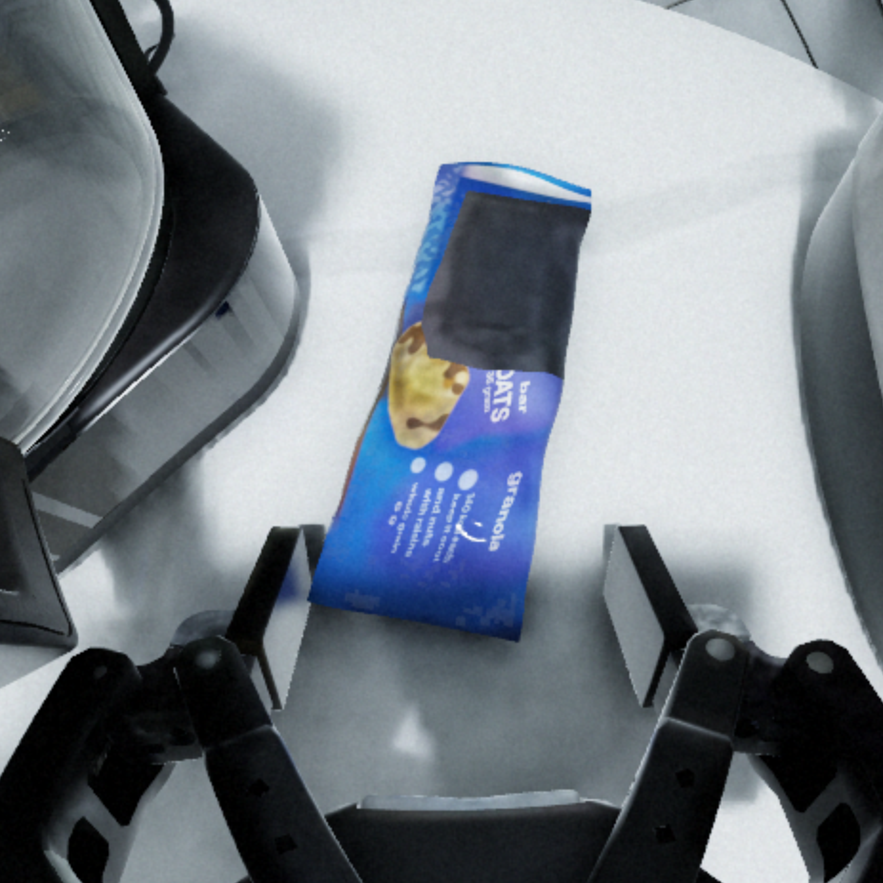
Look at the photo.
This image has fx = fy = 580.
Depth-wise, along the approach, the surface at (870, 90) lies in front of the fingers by 14.4 centimeters.
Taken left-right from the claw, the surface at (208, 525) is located 6.6 centimeters to the left.
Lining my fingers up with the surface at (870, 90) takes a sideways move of 21.5 centimeters to the right.
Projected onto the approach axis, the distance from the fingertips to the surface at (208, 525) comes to 0.8 centimeters.
